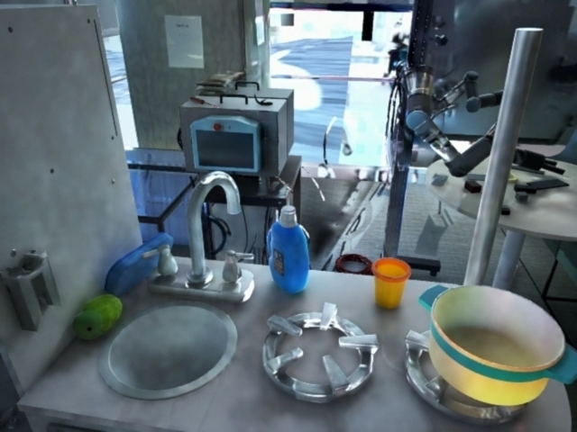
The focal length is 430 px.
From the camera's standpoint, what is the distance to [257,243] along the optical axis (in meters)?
2.20

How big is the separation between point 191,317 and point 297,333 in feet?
0.56

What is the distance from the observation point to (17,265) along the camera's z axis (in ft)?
1.46

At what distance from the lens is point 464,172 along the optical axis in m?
1.69

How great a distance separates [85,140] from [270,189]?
1.54 meters

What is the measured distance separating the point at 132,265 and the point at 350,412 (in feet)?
1.13

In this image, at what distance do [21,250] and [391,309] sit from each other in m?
0.46

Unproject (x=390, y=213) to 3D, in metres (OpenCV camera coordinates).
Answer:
(0.531, -0.012, 2.222)

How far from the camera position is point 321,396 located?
45.4 cm

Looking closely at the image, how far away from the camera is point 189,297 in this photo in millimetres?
614

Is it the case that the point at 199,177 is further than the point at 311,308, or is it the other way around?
the point at 199,177

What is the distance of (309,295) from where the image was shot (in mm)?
619

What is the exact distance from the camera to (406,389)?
473 mm

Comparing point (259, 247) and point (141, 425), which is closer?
point (141, 425)

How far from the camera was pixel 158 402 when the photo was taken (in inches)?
18.04

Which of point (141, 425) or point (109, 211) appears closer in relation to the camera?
point (141, 425)

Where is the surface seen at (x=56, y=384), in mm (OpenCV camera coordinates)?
(-260, 189, 480)
